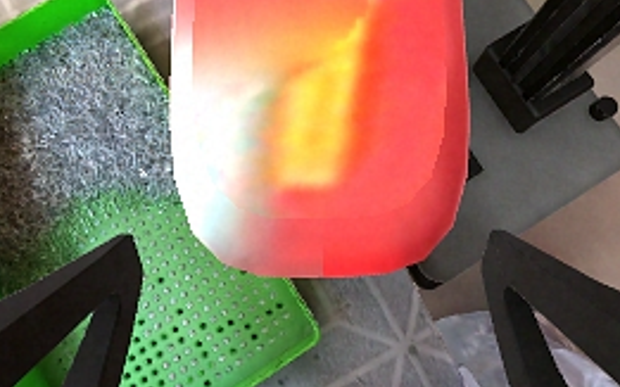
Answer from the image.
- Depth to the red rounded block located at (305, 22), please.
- 13.3 cm
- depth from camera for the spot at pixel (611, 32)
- 56.2 cm
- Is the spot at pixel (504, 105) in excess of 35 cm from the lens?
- yes
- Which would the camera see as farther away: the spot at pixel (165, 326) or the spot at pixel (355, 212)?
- the spot at pixel (165, 326)
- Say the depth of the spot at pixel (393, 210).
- 12.2 cm
